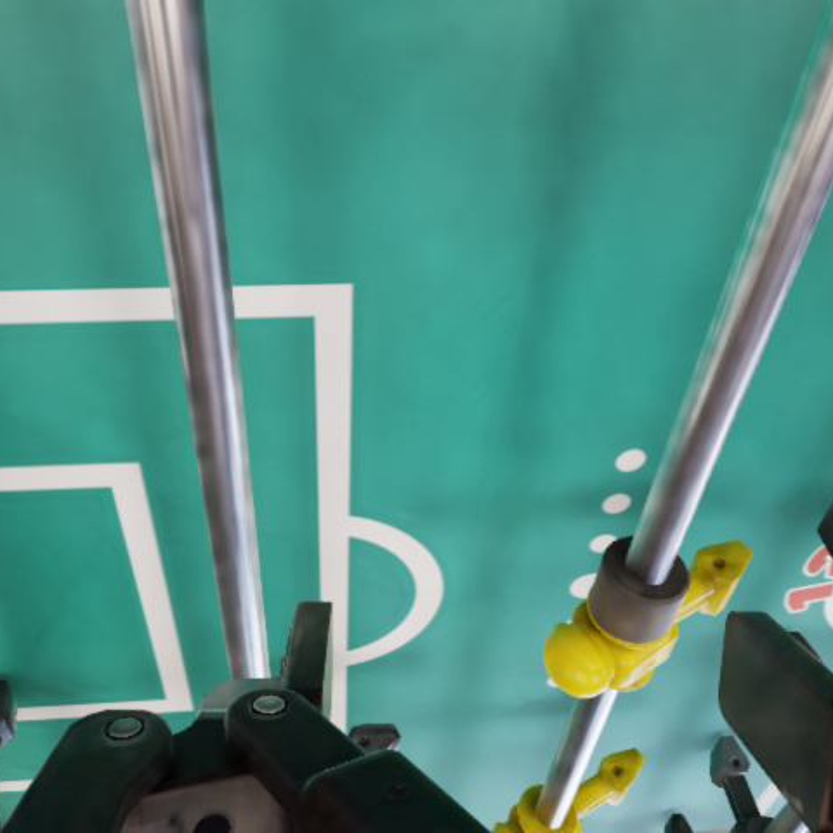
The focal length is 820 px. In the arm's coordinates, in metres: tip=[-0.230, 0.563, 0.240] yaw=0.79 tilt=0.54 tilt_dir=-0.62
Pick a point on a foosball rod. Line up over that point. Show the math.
Foosball rod: at (797, 176)
Going straight down, the gripper lands at: (417, 237)
Offset right in the image ≈ 0.077 m
Offset up in the image ≈ 0.060 m
Image right, in the arm's axes = (cos(yaw), sin(yaw)) = (cos(0.79), sin(0.79)) = (0.704, 0.710)
Image up, in the arm's axes = (-sin(yaw), cos(yaw)) = (-0.710, 0.704)
Move = offset right · image right + offset up · image up = 0.077 · (0.704, 0.710) + 0.060 · (-0.710, 0.704) = (0.012, 0.097) m
New position = tip + move = (-0.230, 0.563) + (0.012, 0.097) = (-0.218, 0.660) m
Distance to move = √(0.012² + 0.097²) = 0.098 m
Lined up to begin with (within 0.02 m)? 0.098 ≥ 0.02, so no
